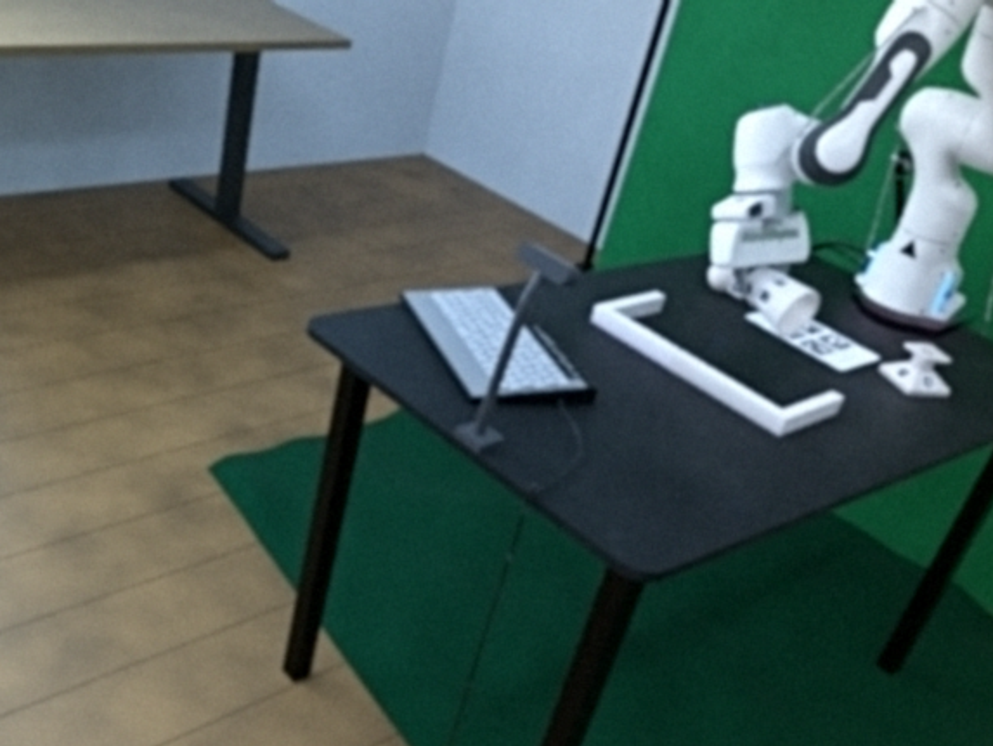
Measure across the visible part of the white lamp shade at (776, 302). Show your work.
True size: about 10.6 cm
Opposite edges: (752, 289), (808, 319)
Size in pixels = sqrt((808 - 752)^2 + (319 - 289)^2) = 64 px
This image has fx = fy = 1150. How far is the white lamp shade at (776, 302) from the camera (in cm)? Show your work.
Depth = focal length * true size / size in pixels = 1150 * 10.6 / 64 = 190.5 cm
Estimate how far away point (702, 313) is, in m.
2.107
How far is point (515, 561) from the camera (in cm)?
258.9
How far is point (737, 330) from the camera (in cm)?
206.8
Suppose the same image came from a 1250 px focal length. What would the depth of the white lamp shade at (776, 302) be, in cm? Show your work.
Depth = focal length * true size / size in pixels = 1250 * 10.6 / 64 = 207.0 cm
